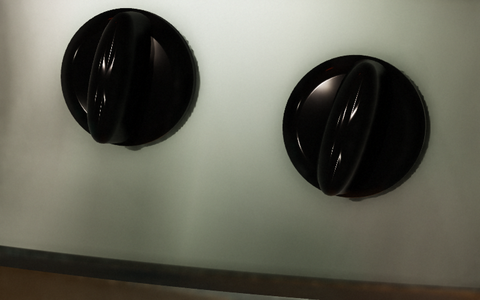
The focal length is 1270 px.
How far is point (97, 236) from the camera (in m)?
0.438
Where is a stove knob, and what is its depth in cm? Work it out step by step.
Location: (367, 100)
Opposite edges: (282, 126), (426, 126)
Size in the image = 426 - 282 = 144 px
True size: about 4.6 cm
Distance from the camera = focal length * true size / size in the image = 1270 * 4.6 / 144 = 40.6 cm
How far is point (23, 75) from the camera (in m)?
0.439
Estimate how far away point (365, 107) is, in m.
0.390
